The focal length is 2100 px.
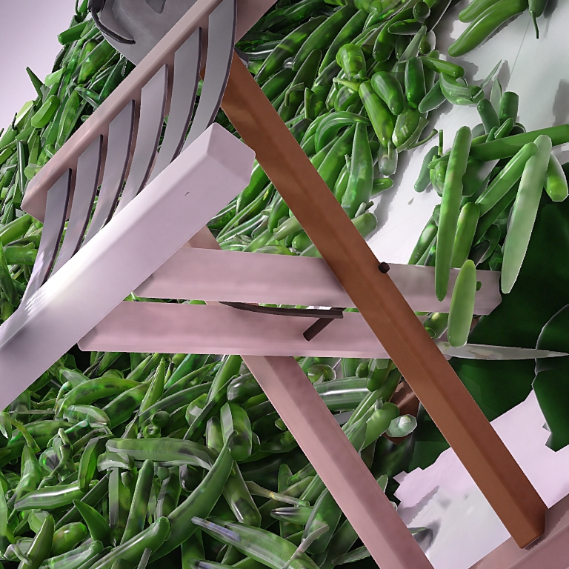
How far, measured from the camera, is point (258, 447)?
1819 millimetres

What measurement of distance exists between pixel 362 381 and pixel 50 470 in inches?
16.03

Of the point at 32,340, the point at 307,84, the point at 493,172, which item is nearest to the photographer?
the point at 32,340

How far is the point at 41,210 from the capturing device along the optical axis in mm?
1585

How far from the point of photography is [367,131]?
2158 mm

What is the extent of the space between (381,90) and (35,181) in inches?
24.67

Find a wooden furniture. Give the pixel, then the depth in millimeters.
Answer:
[158, 228], 1289 millimeters

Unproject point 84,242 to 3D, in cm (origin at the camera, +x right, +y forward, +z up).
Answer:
(-13.6, 142.3, 2.8)

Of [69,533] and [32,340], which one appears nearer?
[32,340]

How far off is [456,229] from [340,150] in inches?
22.11

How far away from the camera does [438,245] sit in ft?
5.019

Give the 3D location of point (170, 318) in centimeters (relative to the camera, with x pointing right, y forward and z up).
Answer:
(-7.7, 141.7, -2.3)

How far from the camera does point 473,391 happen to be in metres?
1.622

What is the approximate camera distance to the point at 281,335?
1.488 m

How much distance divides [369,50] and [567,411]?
2.934 feet

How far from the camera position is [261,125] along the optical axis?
4.837ft

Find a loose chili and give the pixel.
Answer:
[313,372]

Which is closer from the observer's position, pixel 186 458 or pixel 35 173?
pixel 186 458

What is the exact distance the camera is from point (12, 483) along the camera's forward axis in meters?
2.092
